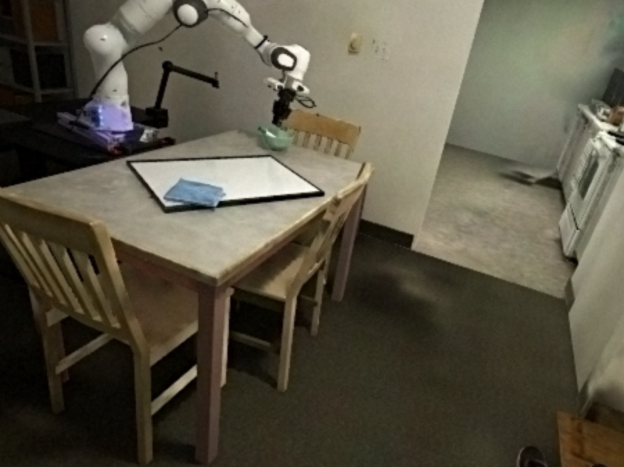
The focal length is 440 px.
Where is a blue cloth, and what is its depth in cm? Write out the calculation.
Location: (208, 198)
Opposite edges: (170, 188), (221, 198)
Size in pixels = sqrt((221 - 170)^2 + (198 - 188)^2) = 52 px
Real size ≈ 15.8 cm
Distance from the camera = focal length * real size / size in pixels = 440 * 15.8 / 52 = 133.7 cm
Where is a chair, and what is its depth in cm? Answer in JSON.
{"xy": [172, 316], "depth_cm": 137.8}
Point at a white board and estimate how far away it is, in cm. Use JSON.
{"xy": [269, 178], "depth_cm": 169.4}
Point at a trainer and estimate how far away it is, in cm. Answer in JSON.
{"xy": [530, 463], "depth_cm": 157.1}
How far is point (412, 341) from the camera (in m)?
2.21
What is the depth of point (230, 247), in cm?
120.9
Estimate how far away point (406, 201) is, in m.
3.02
